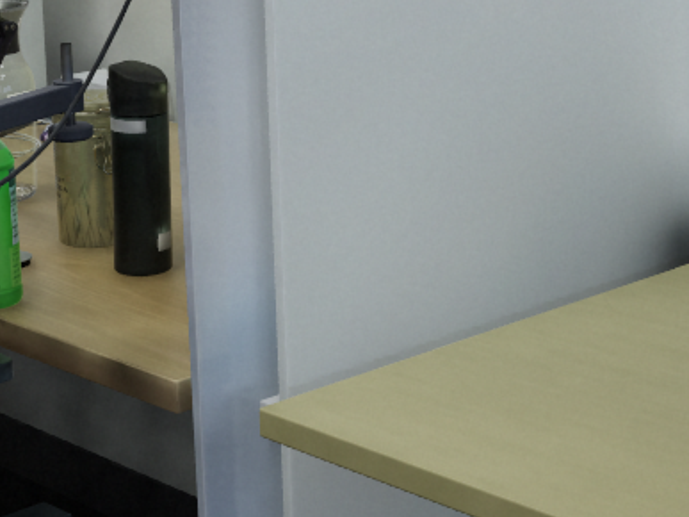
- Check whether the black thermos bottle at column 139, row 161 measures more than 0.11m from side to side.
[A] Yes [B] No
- B
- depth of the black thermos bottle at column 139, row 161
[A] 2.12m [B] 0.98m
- A
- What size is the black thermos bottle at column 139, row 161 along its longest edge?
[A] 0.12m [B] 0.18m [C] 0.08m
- B
